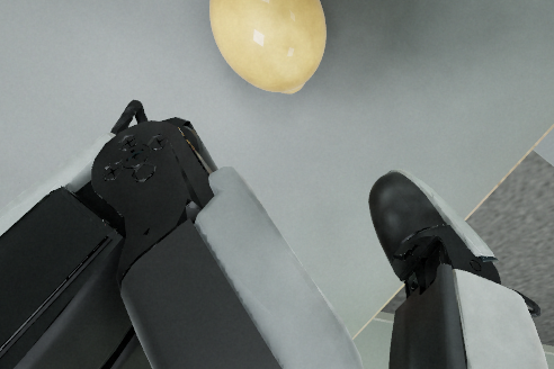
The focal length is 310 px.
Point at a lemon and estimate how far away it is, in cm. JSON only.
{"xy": [260, 8], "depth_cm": 15.3}
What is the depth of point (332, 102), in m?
0.25
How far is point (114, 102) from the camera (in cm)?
25.1
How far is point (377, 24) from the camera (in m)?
0.22
